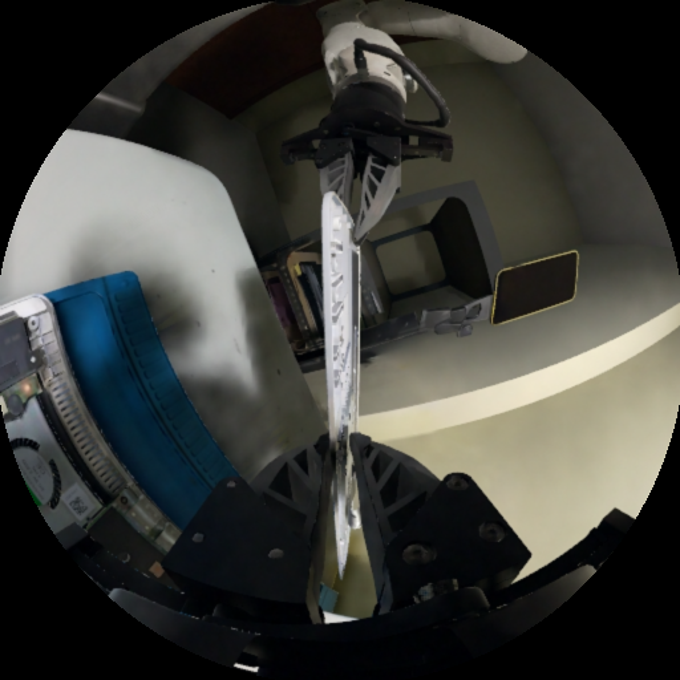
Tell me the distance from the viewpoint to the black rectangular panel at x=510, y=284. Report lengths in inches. 10.2 in
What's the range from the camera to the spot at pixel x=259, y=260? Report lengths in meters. 0.788 m
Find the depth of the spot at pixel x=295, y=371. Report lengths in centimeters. 24.9 cm
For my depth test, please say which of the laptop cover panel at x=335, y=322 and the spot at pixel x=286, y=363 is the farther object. The spot at pixel x=286, y=363
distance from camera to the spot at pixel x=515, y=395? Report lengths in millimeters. 327 mm
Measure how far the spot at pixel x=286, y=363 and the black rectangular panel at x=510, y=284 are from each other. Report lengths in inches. 11.9 in
